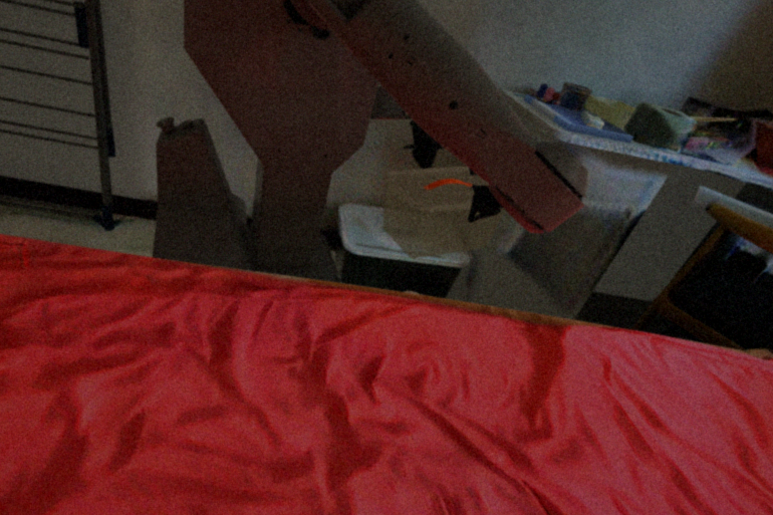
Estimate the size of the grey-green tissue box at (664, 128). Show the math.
Physical size ≈ 17.1 cm
Opposite edges: (629, 118), (691, 136)
Size in the image = √((691 − 629)² + (136 − 118)²) = 65 px
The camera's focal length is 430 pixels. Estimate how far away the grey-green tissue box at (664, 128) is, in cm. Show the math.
Depth = focal length × physical size ÷ size in the image = 430 × 17.1 ÷ 65 = 113.1 cm
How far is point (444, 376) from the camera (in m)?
0.69
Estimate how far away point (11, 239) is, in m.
0.76
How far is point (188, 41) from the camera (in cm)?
77.9
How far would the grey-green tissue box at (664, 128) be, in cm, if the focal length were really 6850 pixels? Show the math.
Depth = focal length × physical size ÷ size in the image = 6850 × 17.1 ÷ 65 = 1802.1 cm
